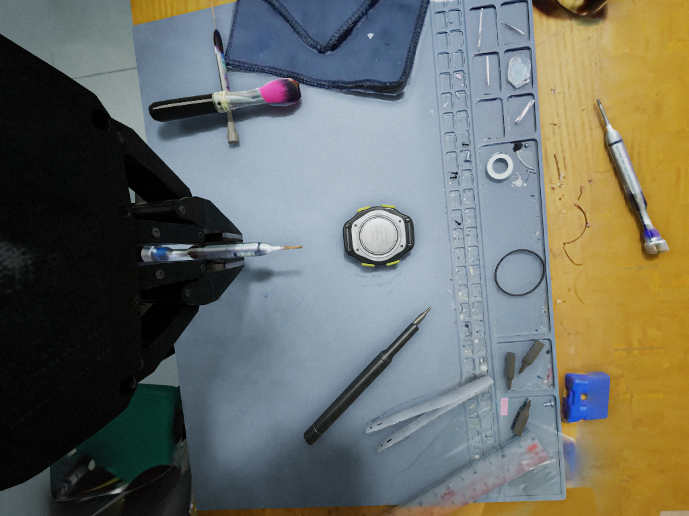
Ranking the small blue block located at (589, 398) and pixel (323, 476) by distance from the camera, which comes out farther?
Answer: Pixel (323, 476).
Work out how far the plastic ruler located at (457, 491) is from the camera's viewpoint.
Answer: 18.7 centimeters.
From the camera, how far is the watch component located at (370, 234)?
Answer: 17.3 centimeters.
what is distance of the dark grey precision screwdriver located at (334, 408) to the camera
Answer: 18.4 centimeters.
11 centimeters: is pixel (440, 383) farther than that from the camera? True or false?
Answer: True.
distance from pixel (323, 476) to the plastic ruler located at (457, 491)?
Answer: 10.0 centimeters.
